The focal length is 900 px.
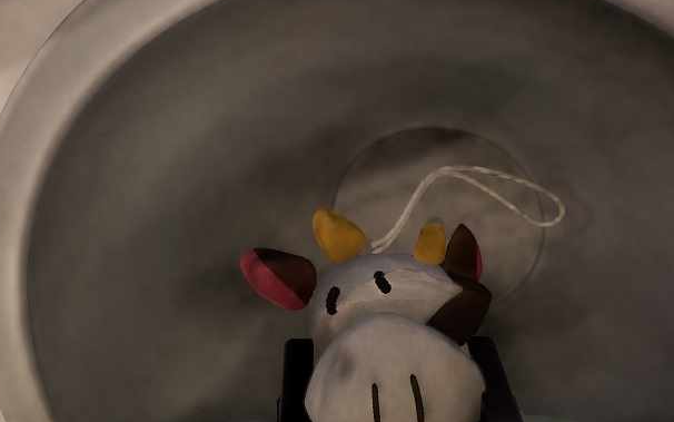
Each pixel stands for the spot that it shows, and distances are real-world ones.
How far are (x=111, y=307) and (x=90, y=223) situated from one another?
2.2 cm

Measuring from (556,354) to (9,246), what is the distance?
12.5 centimetres

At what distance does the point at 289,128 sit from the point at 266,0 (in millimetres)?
46

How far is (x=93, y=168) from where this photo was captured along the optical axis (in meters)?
0.17

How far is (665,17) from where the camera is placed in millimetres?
123

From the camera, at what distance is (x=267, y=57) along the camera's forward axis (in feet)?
0.59

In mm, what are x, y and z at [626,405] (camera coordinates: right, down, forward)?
(64, 43, 200)

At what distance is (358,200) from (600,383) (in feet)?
0.23

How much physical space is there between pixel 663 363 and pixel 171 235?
0.363 feet

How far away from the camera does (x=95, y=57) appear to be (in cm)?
14.2

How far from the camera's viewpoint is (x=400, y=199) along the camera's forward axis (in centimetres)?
21.3

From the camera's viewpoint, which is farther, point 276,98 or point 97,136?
point 276,98

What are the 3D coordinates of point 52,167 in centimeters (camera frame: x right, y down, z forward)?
(-5.0, -0.8, 15.6)

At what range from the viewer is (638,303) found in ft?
0.65

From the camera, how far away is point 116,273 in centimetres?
19.3

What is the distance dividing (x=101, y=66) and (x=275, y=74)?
0.05 meters

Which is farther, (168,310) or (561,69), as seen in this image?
(168,310)

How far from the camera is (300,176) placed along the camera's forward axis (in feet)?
0.69

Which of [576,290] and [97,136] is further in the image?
[576,290]

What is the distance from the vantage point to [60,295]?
179mm

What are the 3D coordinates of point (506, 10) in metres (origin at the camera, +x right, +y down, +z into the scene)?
(0.031, -0.037, 0.166)
